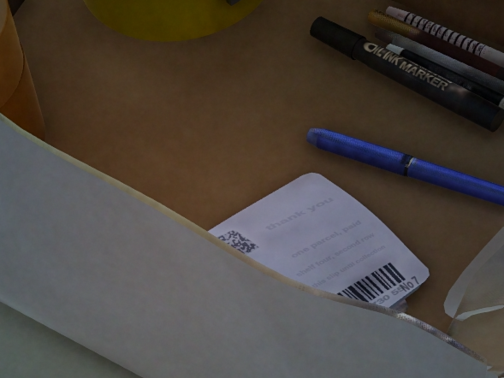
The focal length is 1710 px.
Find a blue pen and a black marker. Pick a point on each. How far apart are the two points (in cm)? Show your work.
Blue pen: pixel (441, 176), depth ≈ 95.5 cm
Black marker: pixel (380, 63), depth ≈ 100.6 cm
Difference across the image ≈ 7.4 cm
Depth difference = 100.6 - 95.5 = 5.1 cm
Total distance = sqrt(difference across the image^2 + depth difference^2) = sqrt(7.4^2 + 5.1^2) = 9.0 cm
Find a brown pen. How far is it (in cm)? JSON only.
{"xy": [399, 25], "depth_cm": 102.8}
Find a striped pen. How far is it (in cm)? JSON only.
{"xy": [490, 54], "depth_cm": 100.5}
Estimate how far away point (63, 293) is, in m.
0.87
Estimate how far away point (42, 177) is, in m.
0.79
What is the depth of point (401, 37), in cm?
102.2
